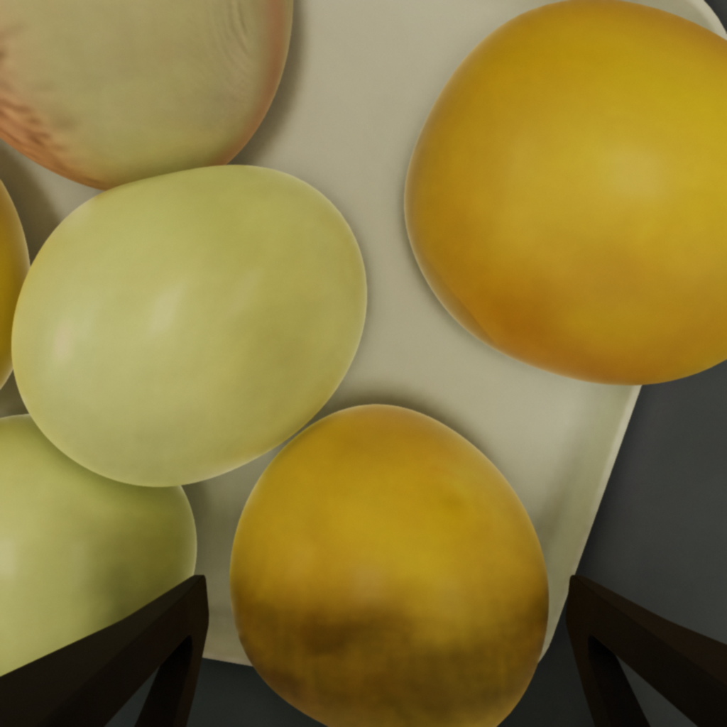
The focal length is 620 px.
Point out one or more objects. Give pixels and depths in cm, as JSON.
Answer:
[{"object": "pale green fruit", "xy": [116, 347], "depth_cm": 11.5}, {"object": "yellow fruit", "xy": [360, 621], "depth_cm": 12.0}]

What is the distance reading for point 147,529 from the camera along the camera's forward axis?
160mm

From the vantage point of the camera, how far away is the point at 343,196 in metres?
0.179

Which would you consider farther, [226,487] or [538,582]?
[226,487]

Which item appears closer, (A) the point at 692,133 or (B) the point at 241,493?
(A) the point at 692,133

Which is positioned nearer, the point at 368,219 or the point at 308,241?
the point at 308,241

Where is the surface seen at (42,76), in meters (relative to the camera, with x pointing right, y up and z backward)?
(-0.058, 0.052, -0.112)

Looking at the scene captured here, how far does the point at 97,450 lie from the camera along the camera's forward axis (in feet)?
0.419

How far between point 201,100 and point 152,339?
0.049m

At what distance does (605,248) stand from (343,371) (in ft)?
0.226

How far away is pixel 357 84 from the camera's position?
17.1 cm

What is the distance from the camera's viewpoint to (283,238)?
12.4 centimetres

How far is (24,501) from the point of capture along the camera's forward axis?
0.142m

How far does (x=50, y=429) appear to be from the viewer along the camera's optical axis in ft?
0.431

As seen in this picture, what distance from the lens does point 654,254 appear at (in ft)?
0.360

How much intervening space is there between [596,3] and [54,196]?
147 mm

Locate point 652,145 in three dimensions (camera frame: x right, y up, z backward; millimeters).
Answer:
(48, 36, -104)

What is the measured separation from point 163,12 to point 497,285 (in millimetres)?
79
